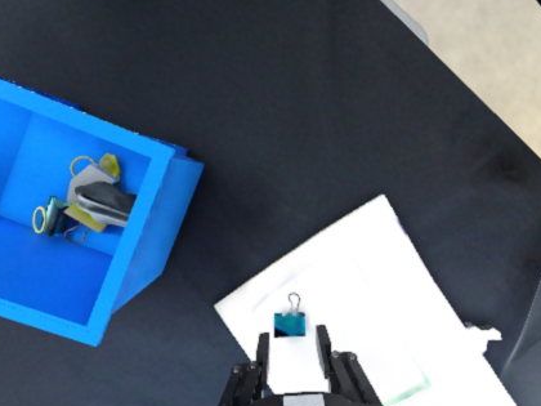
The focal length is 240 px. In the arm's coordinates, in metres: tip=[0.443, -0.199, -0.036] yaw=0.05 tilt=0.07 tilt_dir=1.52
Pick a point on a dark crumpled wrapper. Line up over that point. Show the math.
Dark crumpled wrapper: pixel (112, 209)
Spot straight below the gripper: (291, 321)
Error right in the picture ≈ -0.131 m
Error up in the picture ≈ 0.099 m
Picture right, in the arm's axes = (cos(yaw), sin(yaw)) = (cos(0.05), sin(0.05)) = (0.999, 0.050)
Picture up, in the arm's axes = (-sin(yaw), cos(yaw)) = (-0.050, 0.999)
Move = error right * picture right + error up * picture up = -0.131 * (0.999, 0.050) + 0.099 * (-0.050, 0.999) = (-0.136, 0.092) m
New position = tip + move = (0.443, -0.199) + (-0.136, 0.092) = (0.307, -0.107) m
Distance to move = sqrt((-0.136)^2 + 0.092^2) = 0.164 m
Already lined up (within 0.02 m)? 0.164 >= 0.02, so no
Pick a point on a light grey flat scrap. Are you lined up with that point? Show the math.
Light grey flat scrap: pixel (86, 178)
Spot straight below the gripper: (291, 321)
Error right in the picture ≈ -0.154 m
Error up in the picture ≈ 0.123 m
Picture right, in the arm's axes = (cos(yaw), sin(yaw)) = (cos(0.05), sin(0.05)) = (0.999, 0.050)
Picture up, in the arm's axes = (-sin(yaw), cos(yaw)) = (-0.050, 0.999)
Move = error right * picture right + error up * picture up = -0.154 * (0.999, 0.050) + 0.123 * (-0.050, 0.999) = (-0.160, 0.115) m
New position = tip + move = (0.443, -0.199) + (-0.160, 0.115) = (0.283, -0.084) m
Distance to move = sqrt((-0.160)^2 + 0.115^2) = 0.197 m
Lined up (within 0.02 m)? 0.197 >= 0.02, so no
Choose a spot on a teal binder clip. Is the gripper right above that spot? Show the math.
Teal binder clip: pixel (54, 214)
Spot straight below the gripper: (291, 321)
Error right in the picture ≈ -0.173 m
Error up in the picture ≈ 0.097 m
Picture right, in the arm's axes = (cos(yaw), sin(yaw)) = (cos(0.05), sin(0.05)) = (0.999, 0.050)
Picture up, in the arm's axes = (-sin(yaw), cos(yaw)) = (-0.050, 0.999)
Move = error right * picture right + error up * picture up = -0.173 * (0.999, 0.050) + 0.097 * (-0.050, 0.999) = (-0.178, 0.088) m
New position = tip + move = (0.443, -0.199) + (-0.178, 0.088) = (0.265, -0.111) m
Distance to move = sqrt((-0.178)^2 + 0.088^2) = 0.199 m
Lined up (within 0.02 m)? 0.199 >= 0.02, so no
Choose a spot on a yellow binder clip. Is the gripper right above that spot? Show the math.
Yellow binder clip: pixel (80, 213)
Spot straight below the gripper: (291, 321)
Error right in the picture ≈ -0.154 m
Error up in the picture ≈ 0.097 m
Picture right, in the arm's axes = (cos(yaw), sin(yaw)) = (cos(0.05), sin(0.05)) = (0.999, 0.050)
Picture up, in the arm's axes = (-sin(yaw), cos(yaw)) = (-0.050, 0.999)
Move = error right * picture right + error up * picture up = -0.154 * (0.999, 0.050) + 0.097 * (-0.050, 0.999) = (-0.159, 0.089) m
New position = tip + move = (0.443, -0.199) + (-0.159, 0.089) = (0.284, -0.110) m
Distance to move = sqrt((-0.159)^2 + 0.089^2) = 0.182 m
Lined up (within 0.02 m)? 0.182 >= 0.02, so no
